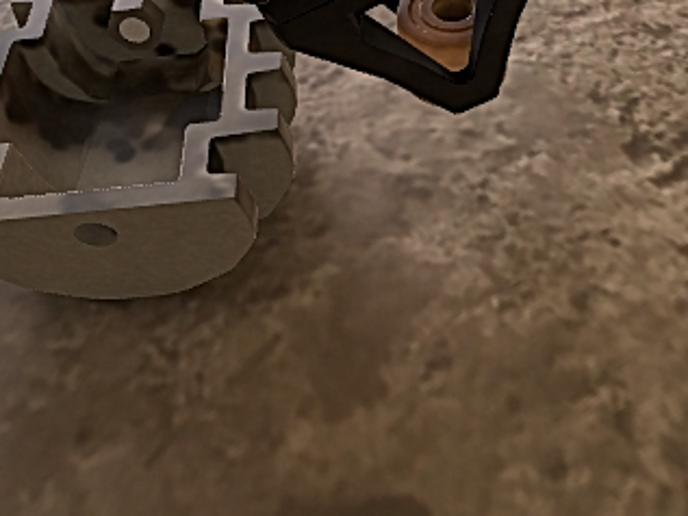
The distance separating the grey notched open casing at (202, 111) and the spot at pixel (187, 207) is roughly 0.07 m.
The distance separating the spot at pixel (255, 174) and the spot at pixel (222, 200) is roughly 0.03 m.
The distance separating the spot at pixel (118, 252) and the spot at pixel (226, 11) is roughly 0.08 m.
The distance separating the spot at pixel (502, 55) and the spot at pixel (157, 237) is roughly 0.11 m.
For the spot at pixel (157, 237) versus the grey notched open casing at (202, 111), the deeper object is the grey notched open casing at (202, 111).
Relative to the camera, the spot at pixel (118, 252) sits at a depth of 0.21 m.
